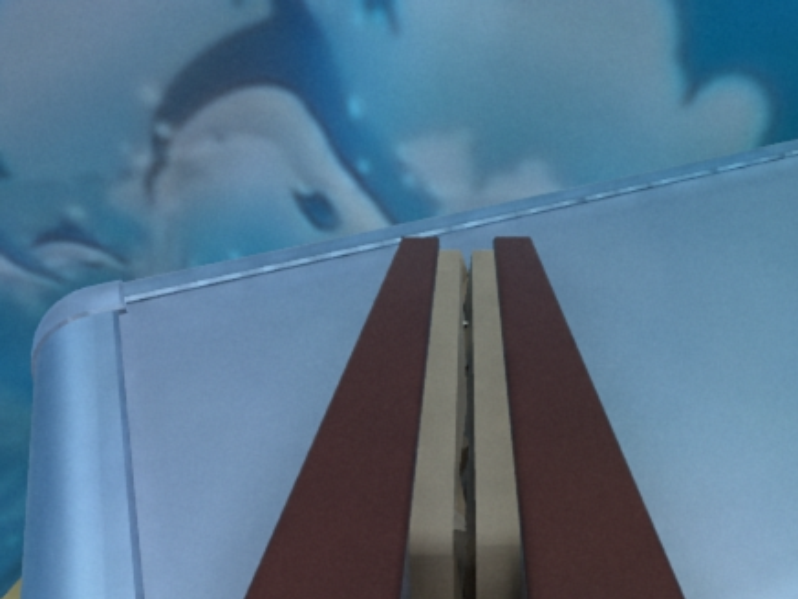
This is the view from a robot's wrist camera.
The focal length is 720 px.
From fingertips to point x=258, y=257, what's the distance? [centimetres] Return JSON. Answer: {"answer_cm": 4.8}
